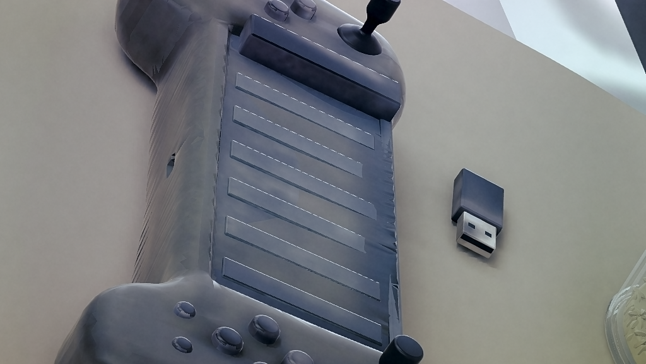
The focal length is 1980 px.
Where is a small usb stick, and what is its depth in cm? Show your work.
Location: (482, 222)
Endpoints: (451, 211), (503, 215)
Span in pixels = √((503 − 451)² + (215 − 211)²) = 52 px
Physical span ≈ 1.7 cm
Depth = focal length × physical span ÷ span in pixels = 1980 × 1.7 ÷ 52 = 64.7 cm
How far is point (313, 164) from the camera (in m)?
0.541
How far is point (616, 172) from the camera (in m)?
0.708
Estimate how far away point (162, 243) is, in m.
0.495
